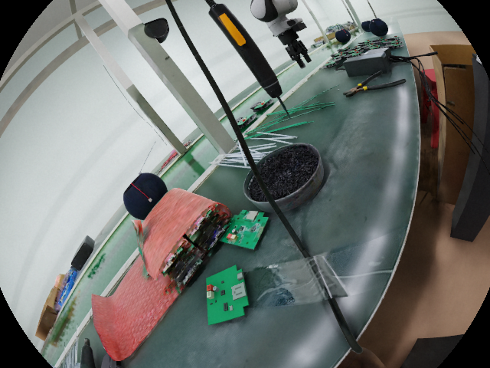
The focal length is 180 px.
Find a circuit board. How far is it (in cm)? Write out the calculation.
Position in the image: (253, 229)
Endpoints: (236, 245), (253, 210)
Size in pixels = sqrt((253 - 236)^2 + (245 - 210)^2) = 39 px
True size: about 5.0 cm
Depth = focal length * true size / size in pixels = 180 * 5.0 / 39 = 23.1 cm
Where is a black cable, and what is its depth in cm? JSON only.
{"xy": [222, 98], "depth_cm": 15.3}
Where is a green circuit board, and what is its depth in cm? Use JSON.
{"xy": [230, 287], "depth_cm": 17.0}
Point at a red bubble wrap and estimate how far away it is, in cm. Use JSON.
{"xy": [119, 328], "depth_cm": 19.4}
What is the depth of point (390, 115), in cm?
21.2
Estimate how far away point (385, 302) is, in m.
0.485
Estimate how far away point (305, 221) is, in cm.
18.8
